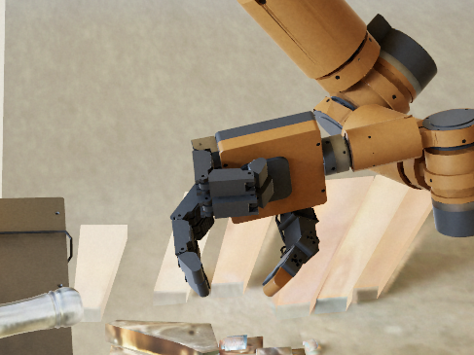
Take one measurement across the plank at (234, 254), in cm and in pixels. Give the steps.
Physical size ≈ 8.4 cm
Endpoints: (221, 249), (254, 262)
Apparent size = √((254 − 221)² + (262 − 249)²) = 35 px
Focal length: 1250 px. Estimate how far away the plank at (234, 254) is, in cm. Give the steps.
Depth = focal length × physical size ÷ apparent size = 1250 × 8.4 ÷ 35 = 300.0 cm
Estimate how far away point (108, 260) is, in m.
2.843
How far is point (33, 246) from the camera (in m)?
2.202
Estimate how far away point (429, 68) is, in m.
1.714
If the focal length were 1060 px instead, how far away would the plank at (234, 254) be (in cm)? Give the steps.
Depth = focal length × physical size ÷ apparent size = 1060 × 8.4 ÷ 35 = 254.4 cm
